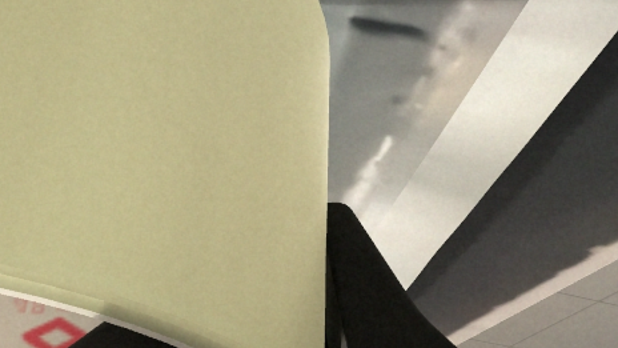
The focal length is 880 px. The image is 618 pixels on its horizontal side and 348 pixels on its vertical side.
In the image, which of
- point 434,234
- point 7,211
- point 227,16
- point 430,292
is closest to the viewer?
point 7,211

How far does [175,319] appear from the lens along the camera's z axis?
0.065m

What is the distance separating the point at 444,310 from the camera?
42.1 cm

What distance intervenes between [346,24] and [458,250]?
0.205m

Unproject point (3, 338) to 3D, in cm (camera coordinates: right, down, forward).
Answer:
(-4.7, 2.5, 13.3)

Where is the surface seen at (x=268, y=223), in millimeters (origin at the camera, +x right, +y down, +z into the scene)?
(-4, 4, 78)

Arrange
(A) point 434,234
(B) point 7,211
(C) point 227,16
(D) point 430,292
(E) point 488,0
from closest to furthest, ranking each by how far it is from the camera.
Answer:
(B) point 7,211, (C) point 227,16, (E) point 488,0, (A) point 434,234, (D) point 430,292

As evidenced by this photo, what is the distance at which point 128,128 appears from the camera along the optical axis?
68 millimetres

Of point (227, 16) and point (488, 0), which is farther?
point (488, 0)

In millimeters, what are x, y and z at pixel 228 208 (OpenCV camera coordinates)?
(-7, 3, 74)

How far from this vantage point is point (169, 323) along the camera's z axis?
6.5 cm

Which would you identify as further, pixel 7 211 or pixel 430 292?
pixel 430 292

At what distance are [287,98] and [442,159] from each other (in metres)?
0.141

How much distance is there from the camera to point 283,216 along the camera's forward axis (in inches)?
3.20

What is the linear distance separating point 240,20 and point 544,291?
13.47 inches

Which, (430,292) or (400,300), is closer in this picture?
(400,300)

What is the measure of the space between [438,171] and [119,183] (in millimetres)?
170

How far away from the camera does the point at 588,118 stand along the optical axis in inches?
11.10

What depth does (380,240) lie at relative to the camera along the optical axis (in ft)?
0.870

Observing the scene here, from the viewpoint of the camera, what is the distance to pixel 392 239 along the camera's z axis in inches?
10.39

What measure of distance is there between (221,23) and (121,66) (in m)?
0.014

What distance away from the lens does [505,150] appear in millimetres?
218
